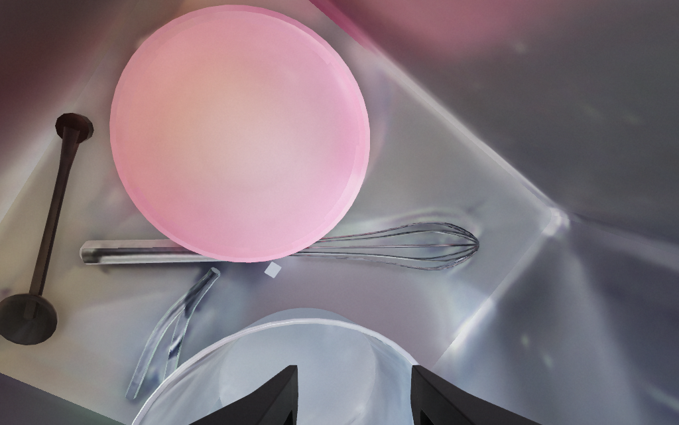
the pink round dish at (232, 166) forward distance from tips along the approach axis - 223 mm
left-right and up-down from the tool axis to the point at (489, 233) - 150 mm right; 21 mm down
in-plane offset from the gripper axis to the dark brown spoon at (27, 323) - 277 mm left; 81 mm down
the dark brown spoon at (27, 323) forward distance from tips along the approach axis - 198 mm
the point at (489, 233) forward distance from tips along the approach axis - 274 mm
